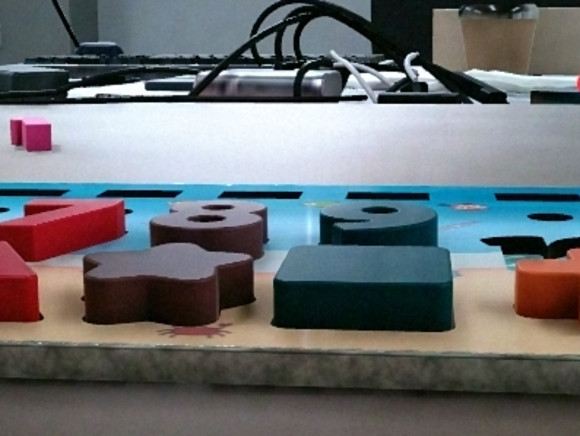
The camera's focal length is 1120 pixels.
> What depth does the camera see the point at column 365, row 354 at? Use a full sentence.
The depth of the point at column 365, row 354 is 18.6 cm.
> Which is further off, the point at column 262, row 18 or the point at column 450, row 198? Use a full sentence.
Of the pair the point at column 262, row 18 and the point at column 450, row 198, the one farther out is the point at column 262, row 18.
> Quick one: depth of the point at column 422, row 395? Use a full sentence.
Relative to the camera, the point at column 422, row 395 sits at a depth of 18.6 cm.
